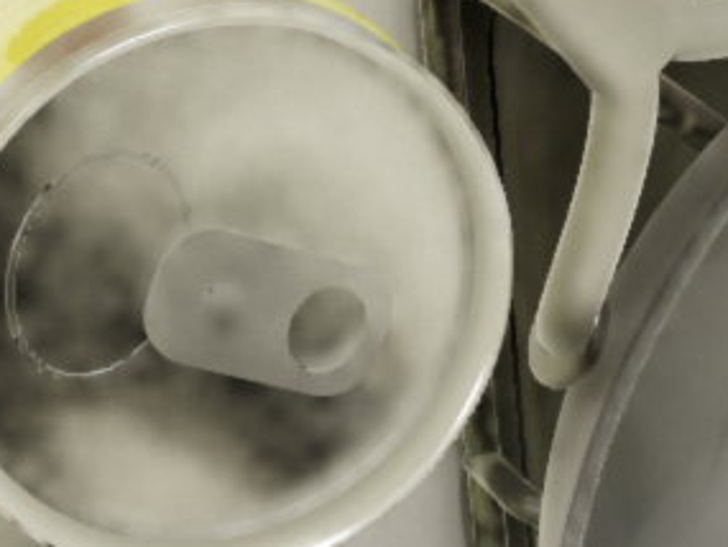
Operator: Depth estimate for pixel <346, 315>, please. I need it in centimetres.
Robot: 16.3
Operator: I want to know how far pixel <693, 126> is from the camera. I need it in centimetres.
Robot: 29.8
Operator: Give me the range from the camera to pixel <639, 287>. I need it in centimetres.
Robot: 26.1
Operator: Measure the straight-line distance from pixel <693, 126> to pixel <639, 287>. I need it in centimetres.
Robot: 4.8
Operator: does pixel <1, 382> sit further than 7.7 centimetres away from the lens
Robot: Yes.
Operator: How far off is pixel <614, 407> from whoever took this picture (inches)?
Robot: 10.0
